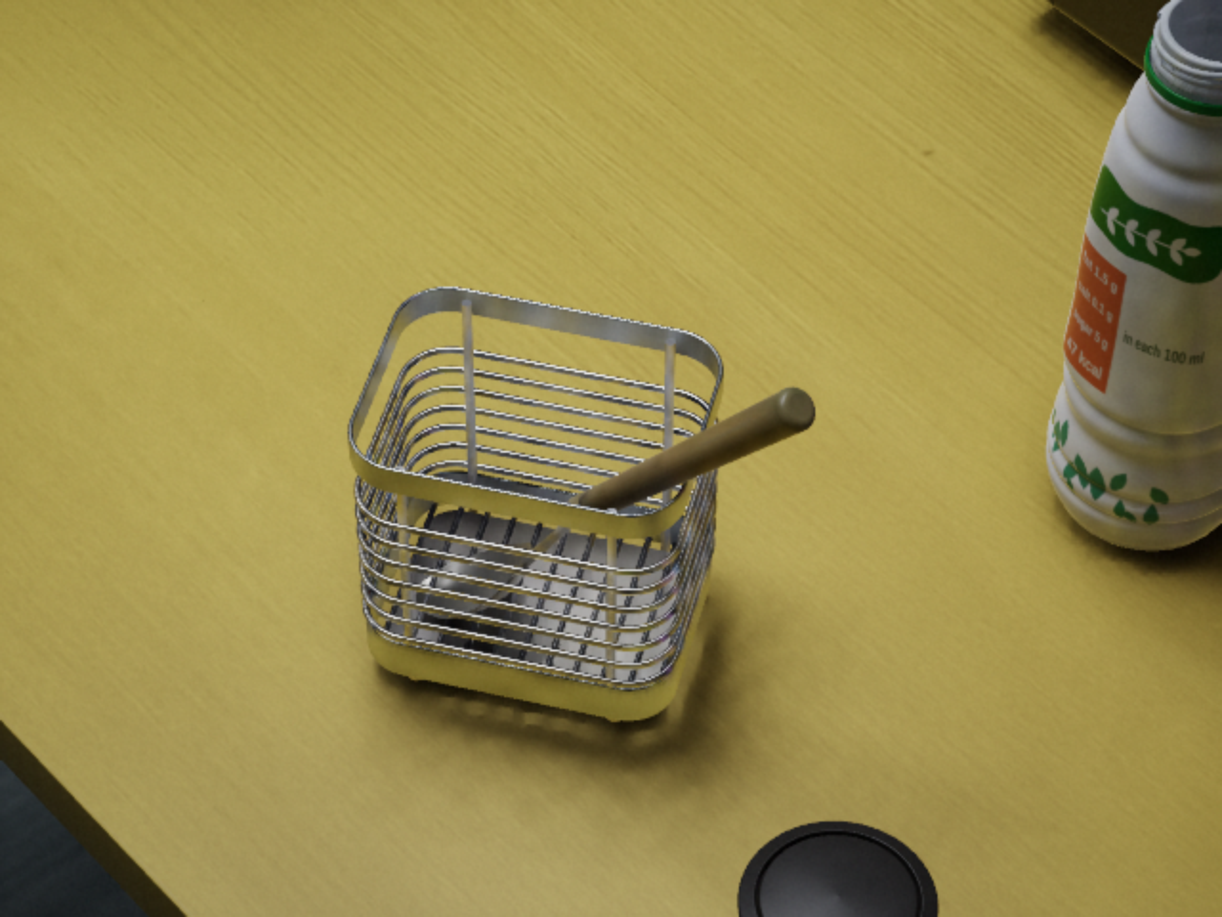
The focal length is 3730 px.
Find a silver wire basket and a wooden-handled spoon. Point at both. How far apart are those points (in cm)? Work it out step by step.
Silver wire basket: at (585, 648), depth ≈ 113.7 cm
Wooden-handled spoon: at (747, 425), depth ≈ 101.8 cm
Gap across the image ≈ 8.1 cm
Depth gap = 113.7 − 101.8 = 11.9 cm
Distance = √(gap across the image² + depth gap²) = √(8.1² + 11.9²) = 14.4 cm
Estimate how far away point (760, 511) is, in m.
1.189
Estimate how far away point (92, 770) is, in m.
1.119
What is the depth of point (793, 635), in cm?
115.5
